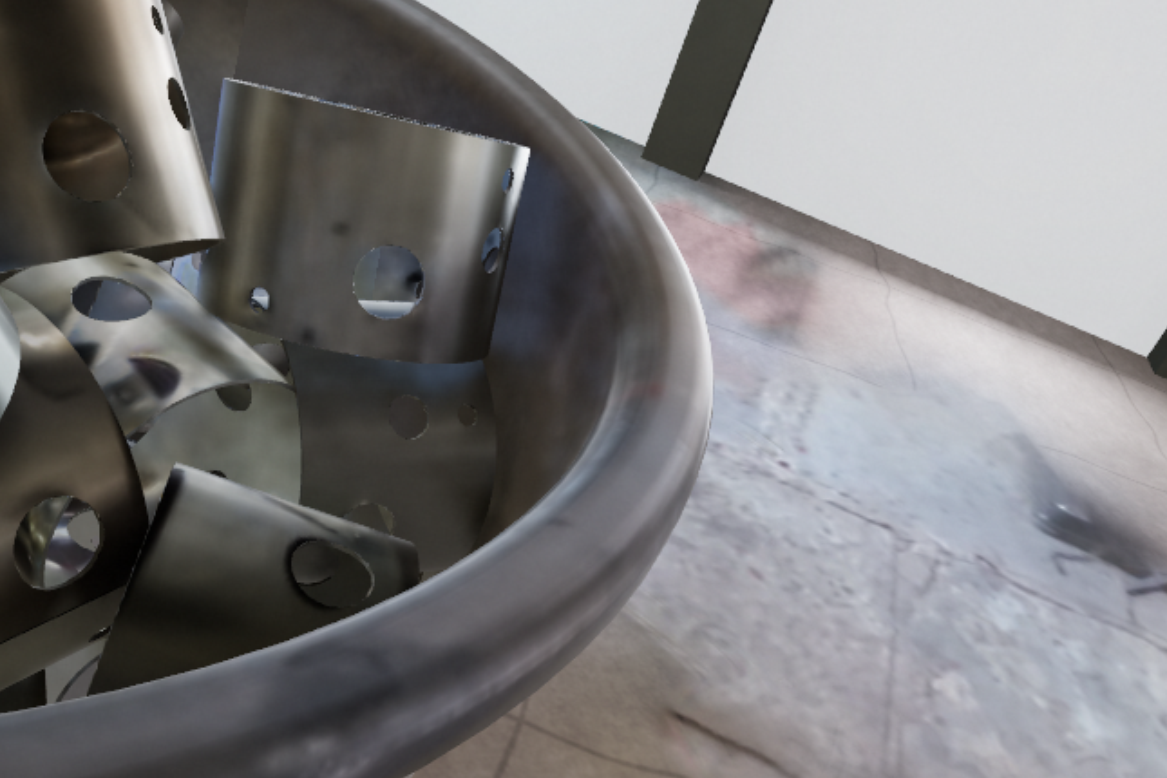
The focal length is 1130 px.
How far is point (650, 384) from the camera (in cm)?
28.6
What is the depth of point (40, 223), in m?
0.287
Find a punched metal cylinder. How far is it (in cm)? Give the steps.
Position in the image: (328, 248)
Opposite edges: (328, 350), (377, 112)
Apparent size = sqrt((377 - 328)^2 + (350 - 112)^2) = 243 px
Real size ≈ 7.3 cm
Distance from the camera = focal length * real size / apparent size = 1130 * 7.3 / 243 = 33.9 cm
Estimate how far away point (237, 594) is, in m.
0.288
